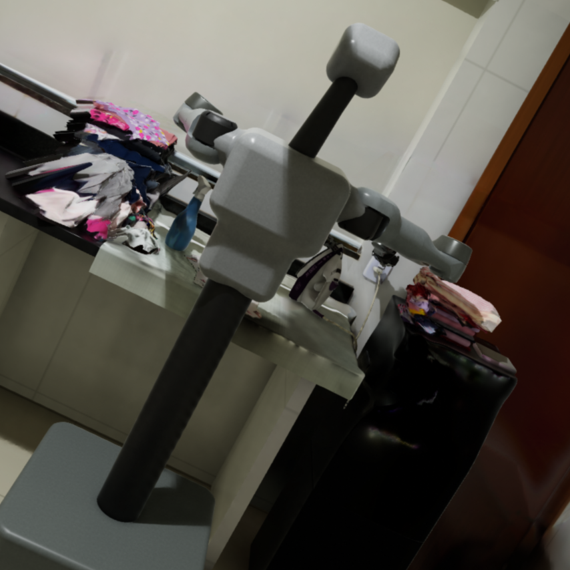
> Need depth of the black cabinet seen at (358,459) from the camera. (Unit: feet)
8.0
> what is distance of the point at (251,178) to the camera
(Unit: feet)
6.2
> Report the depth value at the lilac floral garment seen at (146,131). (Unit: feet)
8.4
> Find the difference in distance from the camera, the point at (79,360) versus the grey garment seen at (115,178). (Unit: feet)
2.2
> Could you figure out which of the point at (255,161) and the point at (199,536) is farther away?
point at (199,536)
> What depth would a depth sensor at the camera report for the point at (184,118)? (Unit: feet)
7.0
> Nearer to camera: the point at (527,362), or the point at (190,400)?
point at (190,400)
